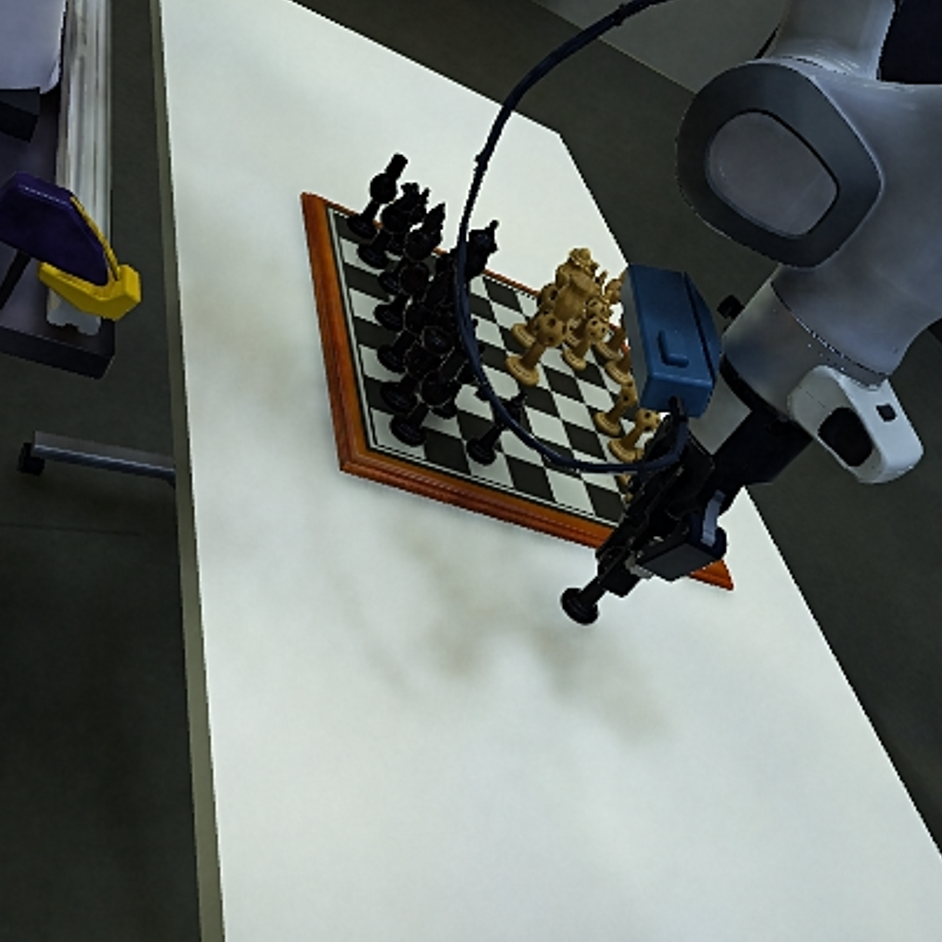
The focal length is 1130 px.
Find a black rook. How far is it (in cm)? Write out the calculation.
Location: (413, 422)
Edges: (400, 442), (458, 347)
Apparent size = √((458 - 400)² + (442 - 347)²) = 111 px
Physical size ≈ 8.4 cm
Depth = focal length · physical size / apparent size = 1130 · 8.4 / 111 = 85.5 cm
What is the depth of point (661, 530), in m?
0.726
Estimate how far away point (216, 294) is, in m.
0.862
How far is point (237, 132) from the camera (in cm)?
106.9
